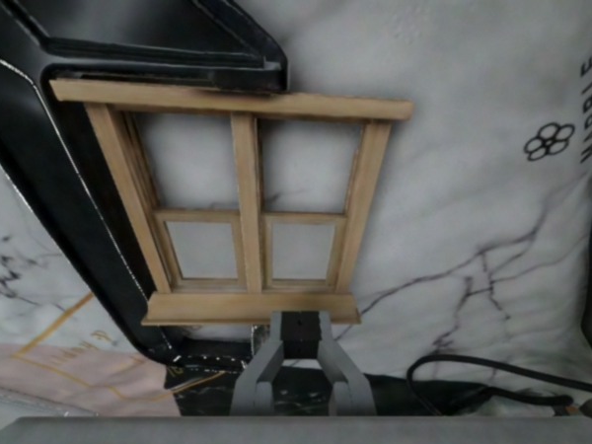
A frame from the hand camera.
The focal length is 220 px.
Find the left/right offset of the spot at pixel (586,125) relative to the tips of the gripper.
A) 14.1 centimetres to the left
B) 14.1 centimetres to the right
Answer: B
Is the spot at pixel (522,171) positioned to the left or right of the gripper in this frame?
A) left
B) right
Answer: B
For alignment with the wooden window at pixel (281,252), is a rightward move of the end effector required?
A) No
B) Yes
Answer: A
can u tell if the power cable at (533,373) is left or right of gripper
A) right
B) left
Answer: A
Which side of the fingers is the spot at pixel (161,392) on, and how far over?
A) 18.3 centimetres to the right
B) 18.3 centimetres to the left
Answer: B
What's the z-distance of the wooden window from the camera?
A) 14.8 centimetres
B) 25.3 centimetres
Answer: A
